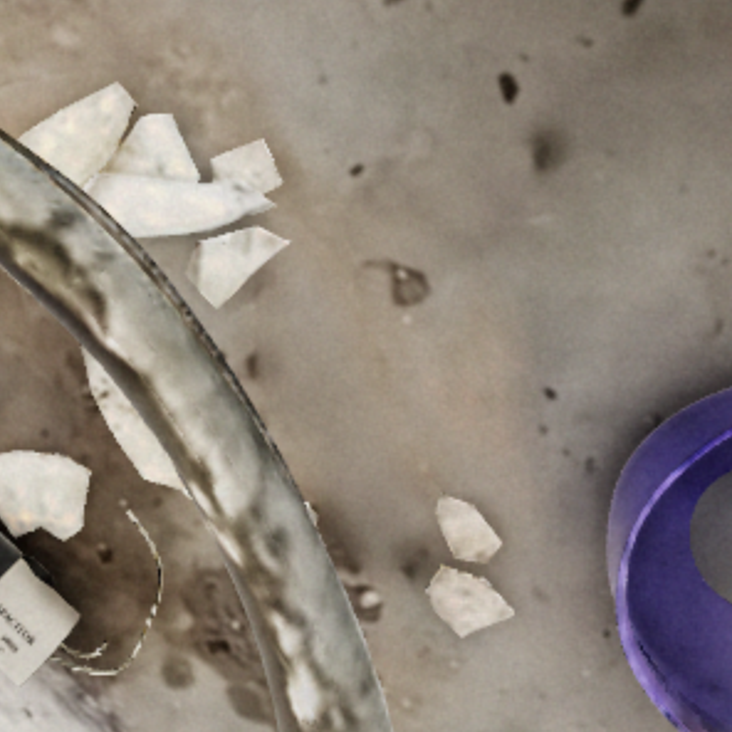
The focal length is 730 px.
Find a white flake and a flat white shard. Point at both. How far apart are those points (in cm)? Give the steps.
White flake: pixel (485, 607), depth: about 22.5 cm
Flat white shard: pixel (223, 258), depth: about 22.2 cm
Offset across the image: about 13.5 cm
Depth offset = 22.5 - 22.2 = 0.3 cm
Total distance = sqrt(offset across the image^2 + depth offset^2) = sqrt(13.5^2 + 0.3^2) = 13.5 cm
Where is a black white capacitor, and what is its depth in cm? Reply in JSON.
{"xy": [18, 641], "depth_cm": 22.9}
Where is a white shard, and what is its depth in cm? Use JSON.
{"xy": [23, 480], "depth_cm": 24.5}
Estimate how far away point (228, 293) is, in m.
0.224
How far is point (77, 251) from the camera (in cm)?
7.0
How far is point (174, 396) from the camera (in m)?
0.070
